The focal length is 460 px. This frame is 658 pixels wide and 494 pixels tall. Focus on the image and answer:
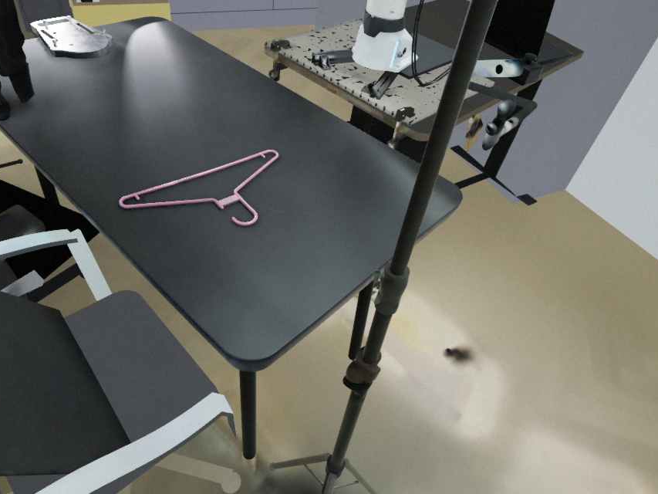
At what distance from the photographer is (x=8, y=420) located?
678 mm

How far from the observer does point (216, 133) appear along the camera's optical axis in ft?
3.77

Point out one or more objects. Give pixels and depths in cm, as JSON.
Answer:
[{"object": "black hanging rod", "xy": [428, 175], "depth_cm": 43.8}, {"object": "metal plate", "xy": [81, 42], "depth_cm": 136.2}, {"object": "pink hanger", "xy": [228, 201], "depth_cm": 96.2}]

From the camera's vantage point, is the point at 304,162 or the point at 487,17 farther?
the point at 304,162

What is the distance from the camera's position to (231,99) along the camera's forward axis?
128.0cm

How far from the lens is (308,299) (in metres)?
0.81

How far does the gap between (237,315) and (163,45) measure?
110.2 cm

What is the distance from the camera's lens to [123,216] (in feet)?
2.95

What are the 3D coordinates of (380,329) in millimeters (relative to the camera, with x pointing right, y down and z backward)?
(68, 109, -608)

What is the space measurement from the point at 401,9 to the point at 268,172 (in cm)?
64.1

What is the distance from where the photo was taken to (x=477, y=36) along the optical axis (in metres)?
0.35

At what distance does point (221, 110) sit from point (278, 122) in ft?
0.52

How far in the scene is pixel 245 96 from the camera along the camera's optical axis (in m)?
1.30

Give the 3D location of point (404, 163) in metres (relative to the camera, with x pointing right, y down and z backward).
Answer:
(0.191, -0.213, -1.162)

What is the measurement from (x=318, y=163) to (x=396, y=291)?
631 millimetres

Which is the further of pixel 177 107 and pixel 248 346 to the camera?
pixel 177 107

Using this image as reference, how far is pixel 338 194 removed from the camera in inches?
40.80
